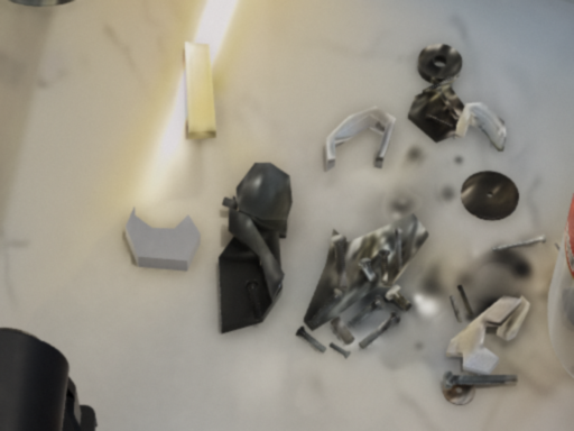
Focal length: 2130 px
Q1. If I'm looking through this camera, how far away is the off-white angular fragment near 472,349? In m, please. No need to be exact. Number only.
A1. 1.3

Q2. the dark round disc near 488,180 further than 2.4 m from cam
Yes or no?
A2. no

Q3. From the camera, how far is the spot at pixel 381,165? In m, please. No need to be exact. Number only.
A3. 1.4

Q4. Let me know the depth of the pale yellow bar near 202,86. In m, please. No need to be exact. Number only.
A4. 1.4

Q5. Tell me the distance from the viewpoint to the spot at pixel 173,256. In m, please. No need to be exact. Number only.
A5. 1.3

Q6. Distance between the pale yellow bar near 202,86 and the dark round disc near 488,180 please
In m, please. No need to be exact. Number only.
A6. 0.2

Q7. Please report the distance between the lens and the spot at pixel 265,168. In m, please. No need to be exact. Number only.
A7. 1.4

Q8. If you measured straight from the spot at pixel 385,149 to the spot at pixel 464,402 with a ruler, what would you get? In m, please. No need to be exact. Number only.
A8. 0.2

